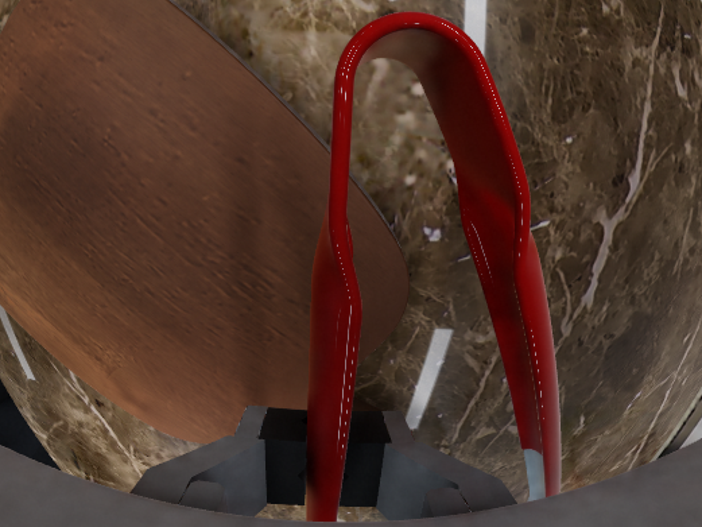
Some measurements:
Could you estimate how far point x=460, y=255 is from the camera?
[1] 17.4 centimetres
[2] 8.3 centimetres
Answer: [1] 17.4 centimetres
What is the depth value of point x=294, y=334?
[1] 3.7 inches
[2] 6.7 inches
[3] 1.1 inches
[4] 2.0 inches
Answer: [2] 6.7 inches
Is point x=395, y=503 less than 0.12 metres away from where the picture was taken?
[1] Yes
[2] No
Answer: [1] Yes
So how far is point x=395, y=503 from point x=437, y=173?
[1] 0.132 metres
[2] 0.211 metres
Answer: [1] 0.132 metres
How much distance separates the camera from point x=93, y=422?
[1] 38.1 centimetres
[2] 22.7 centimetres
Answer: [2] 22.7 centimetres
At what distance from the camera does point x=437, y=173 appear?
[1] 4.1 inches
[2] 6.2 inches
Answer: [2] 6.2 inches
